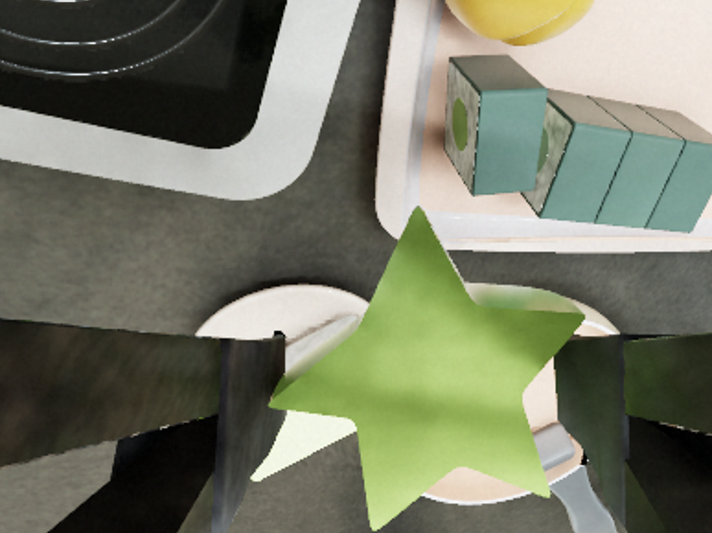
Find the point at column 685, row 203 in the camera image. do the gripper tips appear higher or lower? Lower.
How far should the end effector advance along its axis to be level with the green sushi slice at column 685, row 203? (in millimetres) 120 millimetres.
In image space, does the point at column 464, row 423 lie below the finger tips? Yes.
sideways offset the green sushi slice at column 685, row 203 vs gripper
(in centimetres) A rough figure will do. Right: 9 centimetres.
